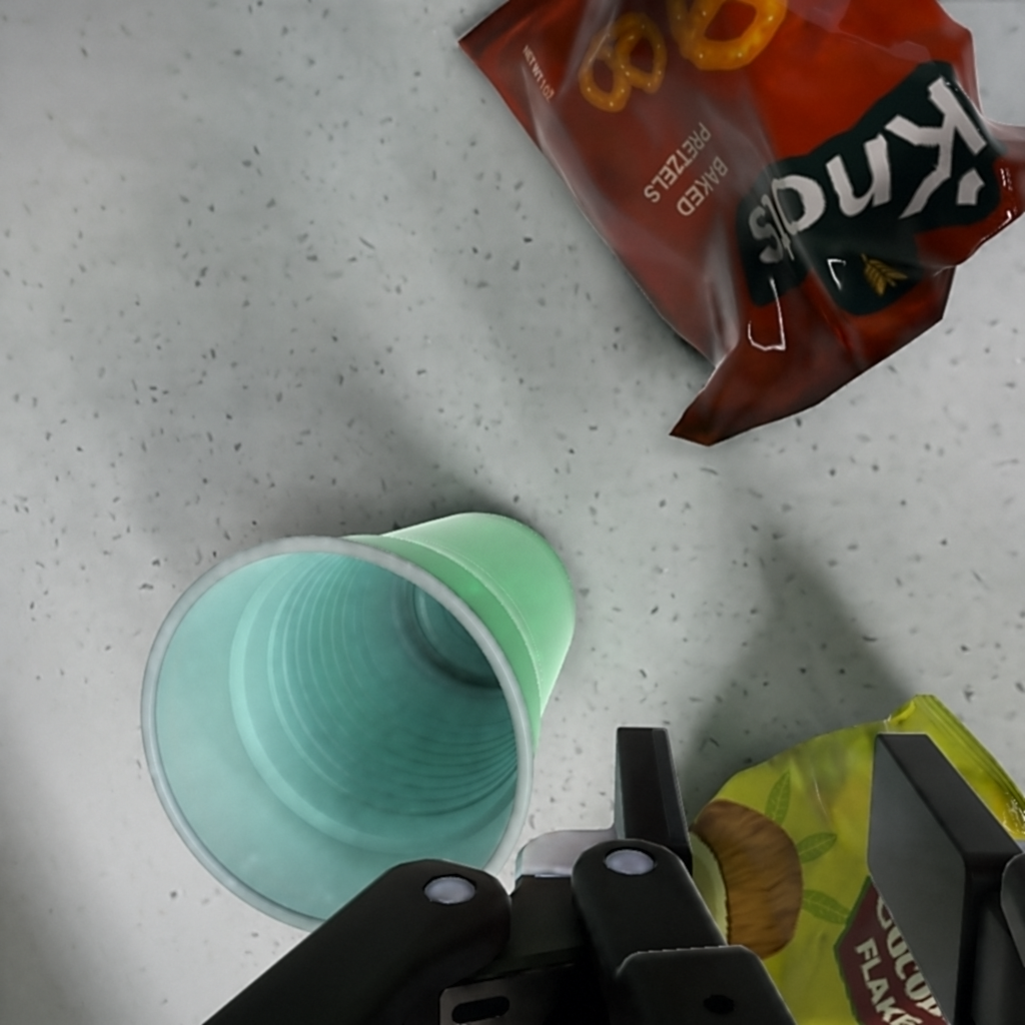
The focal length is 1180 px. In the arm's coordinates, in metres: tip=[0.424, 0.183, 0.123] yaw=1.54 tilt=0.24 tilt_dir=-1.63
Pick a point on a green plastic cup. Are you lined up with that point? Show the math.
Green plastic cup: pixel (267, 672)
Where the gripper would land: (813, 529)
Offset right in the picture ~ -0.134 m
Offset up in the picture ~ -0.032 m
Picture right, in the arm's axes = (cos(yaw), sin(yaw)) = (cos(1.54), sin(1.54)) = (0.031, 1.000)
Picture up, in the arm's axes = (-sin(yaw), cos(yaw)) = (-1.000, 0.031)
Move = offset right * picture right + offset up * picture up = -0.134 * (0.031, 1.000) + (-0.032) * (-1.000, 0.031) = (0.028, -0.135) m
Goal = tip + move = (0.424, 0.183) + (0.028, -0.135) = (0.452, 0.048) m
Length of the move = sqrt(0.028**2 + (-0.135)**2) = 0.138 m
Lined up (within 0.02 m)? 0.138 >= 0.02, so no
